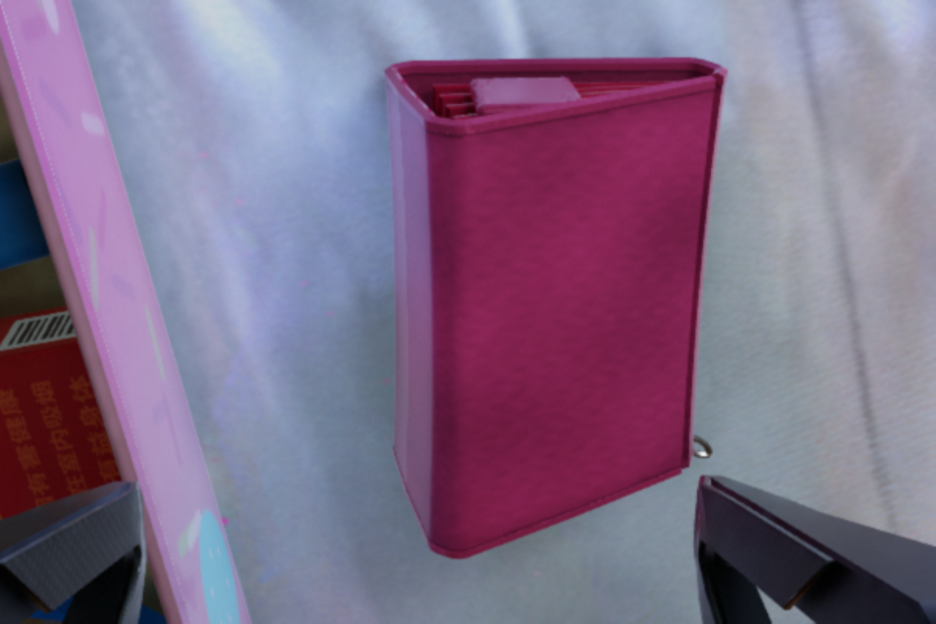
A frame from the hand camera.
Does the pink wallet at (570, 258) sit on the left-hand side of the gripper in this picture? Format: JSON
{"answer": false}

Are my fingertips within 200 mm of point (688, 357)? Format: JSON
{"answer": true}

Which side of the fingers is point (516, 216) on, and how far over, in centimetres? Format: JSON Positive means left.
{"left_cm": -1.7}

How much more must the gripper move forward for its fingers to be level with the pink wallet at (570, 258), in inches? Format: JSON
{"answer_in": 2.3}

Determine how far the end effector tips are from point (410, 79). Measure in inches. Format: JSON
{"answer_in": 4.1}

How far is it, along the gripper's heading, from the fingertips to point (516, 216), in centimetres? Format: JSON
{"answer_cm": 5.0}

